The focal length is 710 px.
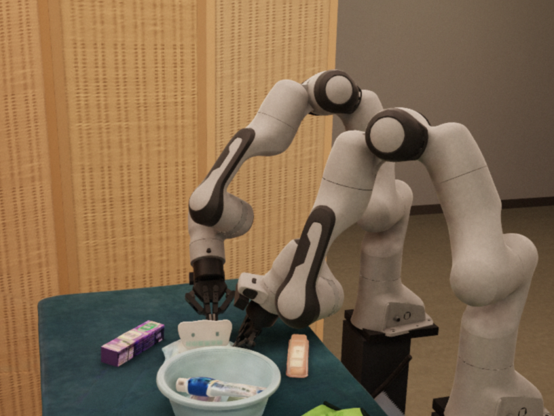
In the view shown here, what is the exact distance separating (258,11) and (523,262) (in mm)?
1492

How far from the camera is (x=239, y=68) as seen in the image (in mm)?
2531

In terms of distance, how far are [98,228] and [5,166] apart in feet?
1.207

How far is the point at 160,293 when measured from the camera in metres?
2.139

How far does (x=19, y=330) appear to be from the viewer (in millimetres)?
2423

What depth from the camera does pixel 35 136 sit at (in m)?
2.279

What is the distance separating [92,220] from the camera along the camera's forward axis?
2.426 metres

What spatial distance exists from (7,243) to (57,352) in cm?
71.9

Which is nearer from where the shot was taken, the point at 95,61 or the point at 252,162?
the point at 95,61

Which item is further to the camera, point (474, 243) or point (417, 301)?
point (417, 301)

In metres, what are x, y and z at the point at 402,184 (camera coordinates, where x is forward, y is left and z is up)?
(1.878, -0.332, 0.062)

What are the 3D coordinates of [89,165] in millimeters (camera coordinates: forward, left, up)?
(2374, 631, 143)

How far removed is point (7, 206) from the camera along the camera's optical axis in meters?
2.305

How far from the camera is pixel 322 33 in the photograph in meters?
2.614

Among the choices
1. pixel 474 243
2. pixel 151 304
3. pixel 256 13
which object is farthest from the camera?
pixel 256 13

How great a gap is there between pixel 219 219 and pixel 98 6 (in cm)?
99.0

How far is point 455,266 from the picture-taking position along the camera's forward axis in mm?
1326
